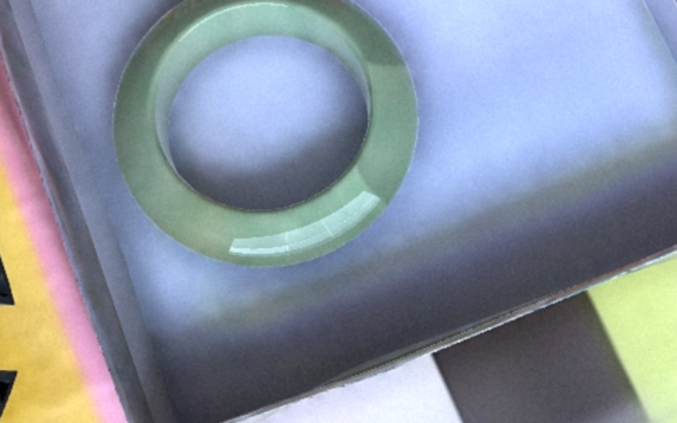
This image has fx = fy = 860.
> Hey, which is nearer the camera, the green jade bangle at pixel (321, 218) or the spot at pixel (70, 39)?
The green jade bangle at pixel (321, 218)
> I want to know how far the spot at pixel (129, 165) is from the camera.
23.0 cm
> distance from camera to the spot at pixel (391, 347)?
23.2 cm
